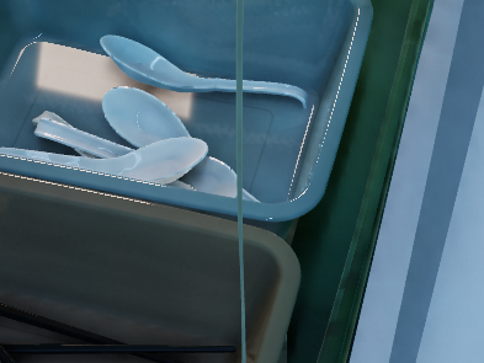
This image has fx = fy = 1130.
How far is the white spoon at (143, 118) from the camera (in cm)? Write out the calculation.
Actual span ≈ 3.9 cm
Opposite edges: (124, 138), (161, 102)
Span in the image = √((161 - 124)² + (138 - 102)²) = 52 px
Distance from the camera = focal length × actual span / span in the image = 1130 × 3.9 / 52 = 84.8 cm
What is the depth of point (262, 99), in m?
0.885
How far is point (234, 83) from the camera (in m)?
0.879
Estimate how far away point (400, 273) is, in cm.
80.8
